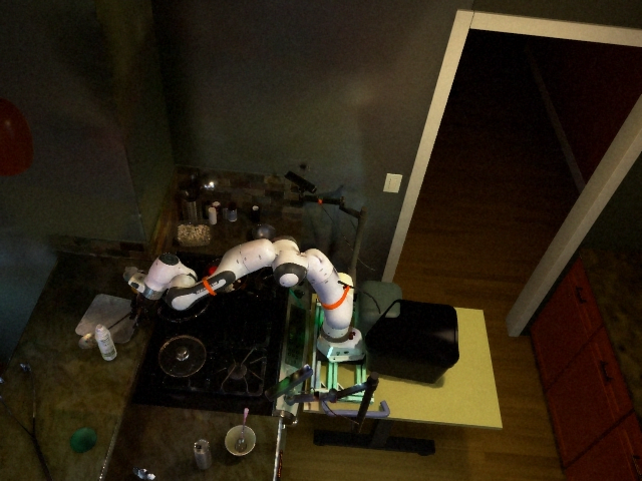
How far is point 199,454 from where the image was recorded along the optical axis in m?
1.92

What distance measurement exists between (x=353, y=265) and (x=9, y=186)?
1.57 metres

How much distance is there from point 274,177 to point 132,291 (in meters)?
0.86

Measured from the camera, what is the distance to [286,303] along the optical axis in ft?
8.38

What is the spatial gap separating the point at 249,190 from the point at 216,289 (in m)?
0.93

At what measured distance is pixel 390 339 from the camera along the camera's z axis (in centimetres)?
232.0

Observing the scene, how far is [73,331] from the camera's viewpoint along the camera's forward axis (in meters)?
2.17

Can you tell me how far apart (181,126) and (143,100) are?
40.2 cm

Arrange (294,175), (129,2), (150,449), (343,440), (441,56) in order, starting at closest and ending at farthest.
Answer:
1. (129,2)
2. (150,449)
3. (441,56)
4. (294,175)
5. (343,440)

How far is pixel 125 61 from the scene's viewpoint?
1.88 metres

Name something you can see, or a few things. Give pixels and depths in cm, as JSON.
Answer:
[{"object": "glass lid", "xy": [176, 358], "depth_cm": 222.3}, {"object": "small bowl", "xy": [249, 432], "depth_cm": 209.2}, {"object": "black container", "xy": [428, 375], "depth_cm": 239.2}, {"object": "grate", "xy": [225, 327], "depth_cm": 240.7}, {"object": "flat rectangular slab", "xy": [104, 311], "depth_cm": 223.0}]

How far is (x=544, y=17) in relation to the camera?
2067 millimetres

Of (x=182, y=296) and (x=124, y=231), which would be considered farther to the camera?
(x=124, y=231)

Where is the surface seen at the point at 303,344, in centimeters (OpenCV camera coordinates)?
(-7.9, 46.6, 247.3)

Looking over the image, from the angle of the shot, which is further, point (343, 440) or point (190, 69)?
point (343, 440)

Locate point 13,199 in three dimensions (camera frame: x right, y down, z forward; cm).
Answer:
(-122.5, -16.2, 219.4)

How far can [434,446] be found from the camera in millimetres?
2984

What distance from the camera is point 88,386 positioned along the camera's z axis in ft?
6.65
